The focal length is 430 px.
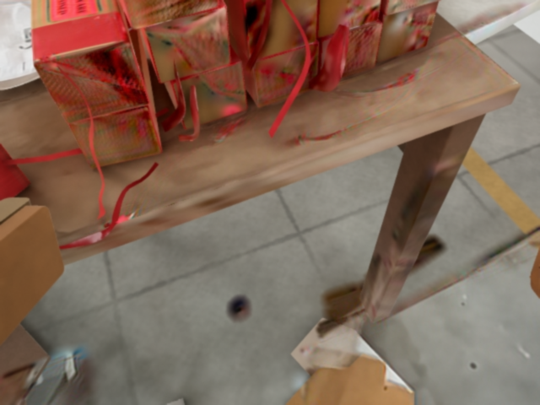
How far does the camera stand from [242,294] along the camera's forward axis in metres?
1.20

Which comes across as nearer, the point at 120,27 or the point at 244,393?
the point at 120,27

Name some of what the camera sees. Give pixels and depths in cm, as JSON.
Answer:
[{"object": "taped box", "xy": [106, 68], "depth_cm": 37.2}]

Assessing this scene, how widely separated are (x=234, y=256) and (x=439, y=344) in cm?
60.5

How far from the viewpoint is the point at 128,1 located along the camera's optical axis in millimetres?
352

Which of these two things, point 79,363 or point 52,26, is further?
point 79,363

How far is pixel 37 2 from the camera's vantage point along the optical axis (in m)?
0.41

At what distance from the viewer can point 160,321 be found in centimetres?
116.4

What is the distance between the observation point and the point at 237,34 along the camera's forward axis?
1.516 feet

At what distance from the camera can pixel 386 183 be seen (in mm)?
1405

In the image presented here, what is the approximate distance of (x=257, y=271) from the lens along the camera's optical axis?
1.24 m

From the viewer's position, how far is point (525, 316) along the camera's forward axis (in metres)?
1.12

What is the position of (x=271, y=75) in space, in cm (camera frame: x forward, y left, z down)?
(47.9, -0.1, -14.3)

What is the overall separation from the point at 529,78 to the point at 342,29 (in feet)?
5.19

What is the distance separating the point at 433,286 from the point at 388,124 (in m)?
0.84

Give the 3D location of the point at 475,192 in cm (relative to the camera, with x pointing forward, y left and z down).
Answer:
(136.7, -65.8, -3.1)

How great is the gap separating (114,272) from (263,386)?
54.7cm
